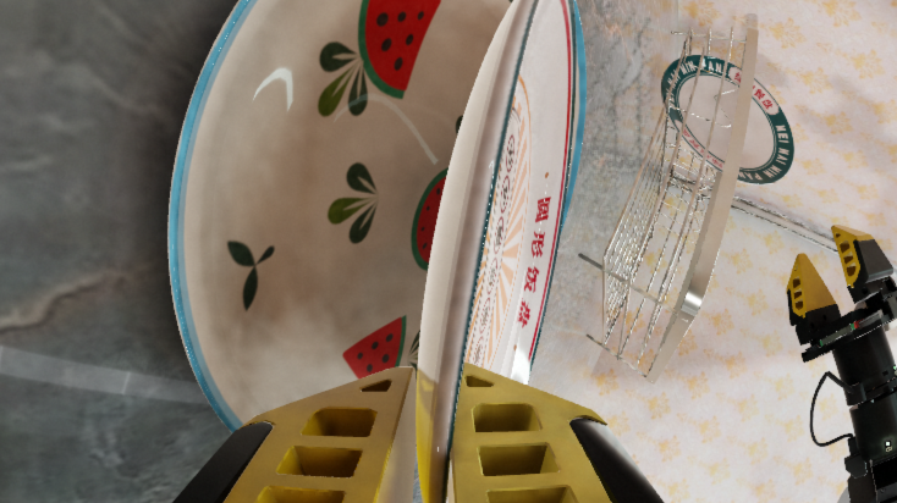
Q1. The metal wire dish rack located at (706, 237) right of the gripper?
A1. Yes

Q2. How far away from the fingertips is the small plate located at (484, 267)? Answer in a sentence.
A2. The small plate located at (484, 267) lies roughly 4.1 centimetres from the fingertips.

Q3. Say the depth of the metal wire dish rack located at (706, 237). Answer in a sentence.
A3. In this image, the depth of the metal wire dish rack located at (706, 237) is roughly 29.8 centimetres.

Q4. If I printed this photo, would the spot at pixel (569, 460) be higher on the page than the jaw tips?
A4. No.

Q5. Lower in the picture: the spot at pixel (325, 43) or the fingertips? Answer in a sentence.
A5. The fingertips are lower in the picture.

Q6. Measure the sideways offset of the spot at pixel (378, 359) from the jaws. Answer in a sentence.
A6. To be in line with the spot at pixel (378, 359), the fingertips should slide 1.9 centimetres left.

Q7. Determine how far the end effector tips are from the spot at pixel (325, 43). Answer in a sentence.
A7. From the end effector fingertips to the spot at pixel (325, 43) it is 8.0 centimetres.

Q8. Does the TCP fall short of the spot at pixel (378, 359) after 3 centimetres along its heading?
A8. Yes

